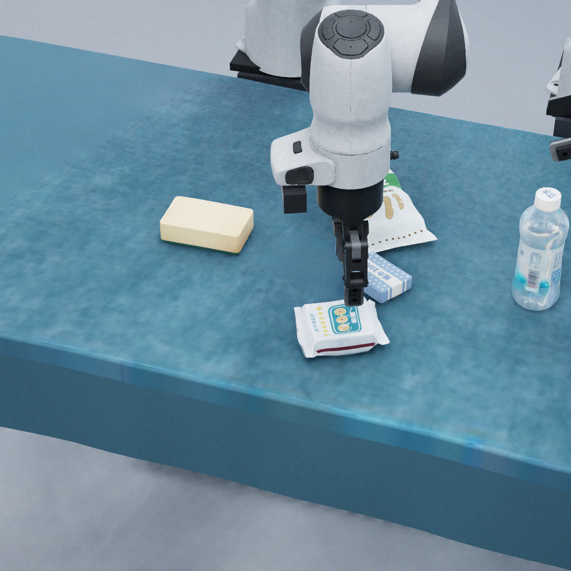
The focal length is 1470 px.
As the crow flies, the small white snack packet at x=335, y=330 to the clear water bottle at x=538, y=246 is 0.9 feet.
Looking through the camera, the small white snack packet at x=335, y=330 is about 5.8 feet away.
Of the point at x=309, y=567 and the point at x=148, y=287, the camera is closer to the point at x=148, y=287.
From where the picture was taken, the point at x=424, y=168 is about 6.9 feet away.
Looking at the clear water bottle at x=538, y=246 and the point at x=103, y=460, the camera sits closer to the clear water bottle at x=538, y=246.
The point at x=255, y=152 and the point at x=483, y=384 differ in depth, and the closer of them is the point at x=483, y=384.
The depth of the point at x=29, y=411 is 6.1 feet.
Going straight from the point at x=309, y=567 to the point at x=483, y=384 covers 2.8 feet.
